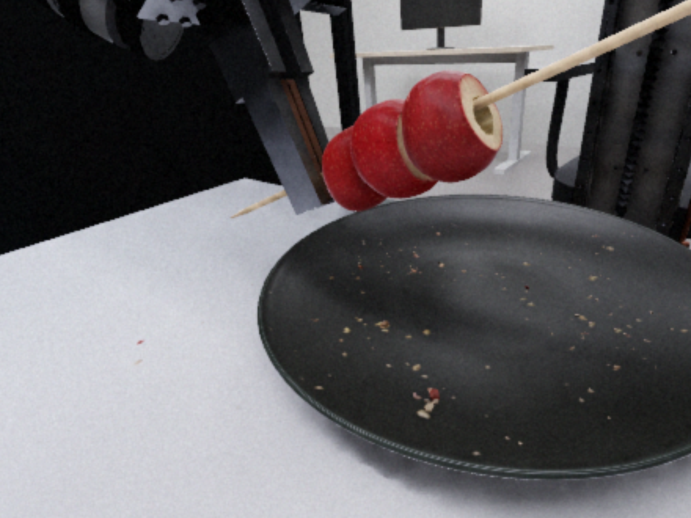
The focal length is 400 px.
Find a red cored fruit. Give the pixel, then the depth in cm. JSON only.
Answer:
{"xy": [448, 112], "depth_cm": 9.8}

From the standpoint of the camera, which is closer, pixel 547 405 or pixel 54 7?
pixel 547 405

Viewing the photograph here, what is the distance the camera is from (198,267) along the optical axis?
0.885 feet

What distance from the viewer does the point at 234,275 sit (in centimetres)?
25.5

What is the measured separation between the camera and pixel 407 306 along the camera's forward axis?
0.187 m

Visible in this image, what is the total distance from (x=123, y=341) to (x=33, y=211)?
3.548ft

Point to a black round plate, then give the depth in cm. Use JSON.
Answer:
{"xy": [552, 339], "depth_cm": 15.4}

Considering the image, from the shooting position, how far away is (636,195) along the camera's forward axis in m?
0.546

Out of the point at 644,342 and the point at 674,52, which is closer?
the point at 644,342

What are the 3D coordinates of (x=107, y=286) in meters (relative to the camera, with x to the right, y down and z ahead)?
(-0.136, 0.016, 0.260)

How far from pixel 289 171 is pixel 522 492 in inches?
5.17

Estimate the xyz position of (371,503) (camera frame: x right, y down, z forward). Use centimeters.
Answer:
(0.9, 7.1, 11.8)

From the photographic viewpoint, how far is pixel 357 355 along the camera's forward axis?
0.155 meters

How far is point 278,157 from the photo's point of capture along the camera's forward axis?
15.6 cm

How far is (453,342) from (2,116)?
1.187 m

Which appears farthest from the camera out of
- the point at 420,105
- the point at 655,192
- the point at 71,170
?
the point at 71,170

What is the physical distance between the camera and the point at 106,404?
17.2 centimetres

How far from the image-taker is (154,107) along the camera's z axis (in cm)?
120.1

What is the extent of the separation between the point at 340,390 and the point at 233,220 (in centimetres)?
23.5
